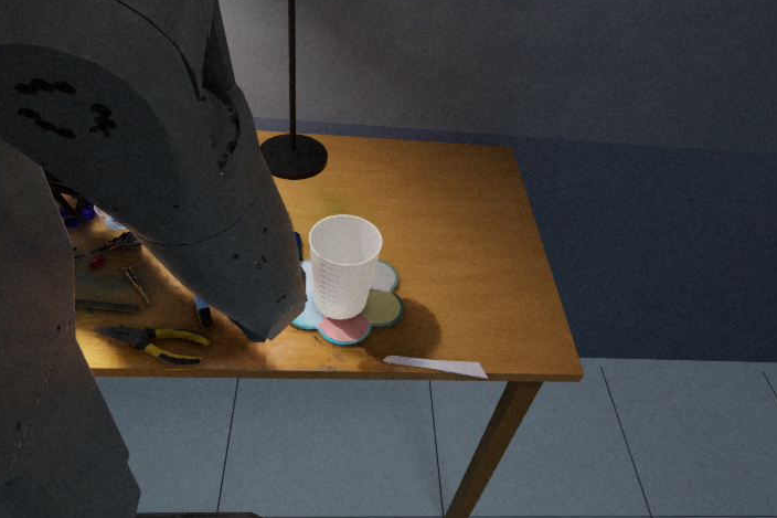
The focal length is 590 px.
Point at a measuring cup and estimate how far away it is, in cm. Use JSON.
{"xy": [330, 241], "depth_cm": 90.6}
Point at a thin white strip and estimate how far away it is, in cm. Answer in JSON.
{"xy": [470, 369], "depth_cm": 88.8}
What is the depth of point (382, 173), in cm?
119.4
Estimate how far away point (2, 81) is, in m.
0.264
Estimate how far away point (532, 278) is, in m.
1.040
